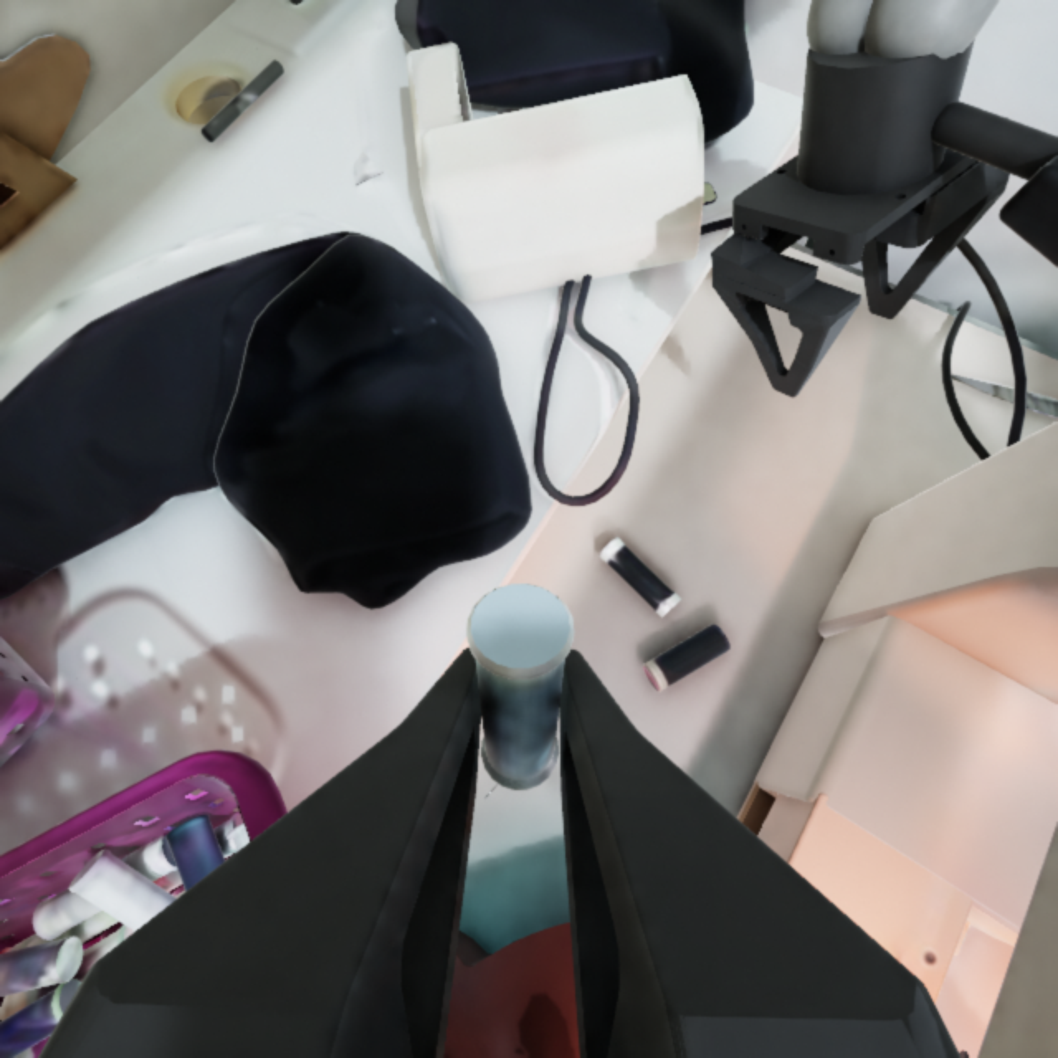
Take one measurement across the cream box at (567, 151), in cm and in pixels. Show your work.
Physical size ≈ 15.8 cm
Opposite edges: (420, 180), (702, 125)
Size in the image = √((702 − 420)² + (180 − 125)²) = 287 px
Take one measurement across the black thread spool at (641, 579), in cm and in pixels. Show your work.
Physical size ≈ 5.7 cm
Opposite edges: (607, 545), (671, 608)
Size in the image = √((671 − 607)² + (608 − 545)²) = 90 px
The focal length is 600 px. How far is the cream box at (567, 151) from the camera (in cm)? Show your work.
Depth = focal length × physical size ÷ size in the image = 600 × 15.8 ÷ 287 = 33.0 cm
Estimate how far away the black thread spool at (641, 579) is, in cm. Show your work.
Depth = focal length × physical size ÷ size in the image = 600 × 5.7 ÷ 90 = 38.0 cm
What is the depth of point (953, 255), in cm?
46.1
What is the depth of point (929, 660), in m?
0.30
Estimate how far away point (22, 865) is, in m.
0.22
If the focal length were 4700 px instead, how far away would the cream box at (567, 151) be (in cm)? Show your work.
Depth = focal length × physical size ÷ size in the image = 4700 × 15.8 ÷ 287 = 258.7 cm
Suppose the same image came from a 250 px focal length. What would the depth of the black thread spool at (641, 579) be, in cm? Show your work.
Depth = focal length × physical size ÷ size in the image = 250 × 5.7 ÷ 90 = 15.8 cm
